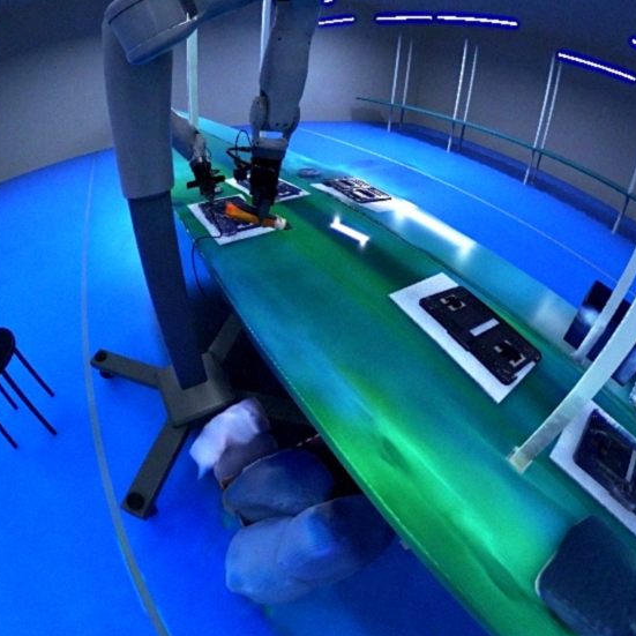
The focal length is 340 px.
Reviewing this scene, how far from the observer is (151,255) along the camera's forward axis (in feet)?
2.40

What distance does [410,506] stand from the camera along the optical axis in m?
0.41

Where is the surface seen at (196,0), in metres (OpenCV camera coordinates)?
(-0.184, -0.478, 0.325)

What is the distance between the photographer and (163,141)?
574 millimetres

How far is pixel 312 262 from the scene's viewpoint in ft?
2.83

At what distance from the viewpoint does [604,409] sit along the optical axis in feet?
1.74

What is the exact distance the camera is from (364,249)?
36.95 inches

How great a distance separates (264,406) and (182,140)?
983 millimetres

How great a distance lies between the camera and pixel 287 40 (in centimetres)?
47.1

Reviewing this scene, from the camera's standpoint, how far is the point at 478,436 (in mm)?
497

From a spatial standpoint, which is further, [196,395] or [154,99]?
[196,395]

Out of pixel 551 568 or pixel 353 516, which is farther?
pixel 353 516

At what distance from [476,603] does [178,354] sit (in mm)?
948

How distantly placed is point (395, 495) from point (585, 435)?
390 mm

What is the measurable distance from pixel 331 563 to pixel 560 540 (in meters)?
0.41

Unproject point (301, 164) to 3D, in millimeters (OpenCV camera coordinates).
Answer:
(-81, -771, 1576)

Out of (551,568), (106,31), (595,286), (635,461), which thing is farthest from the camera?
(595,286)
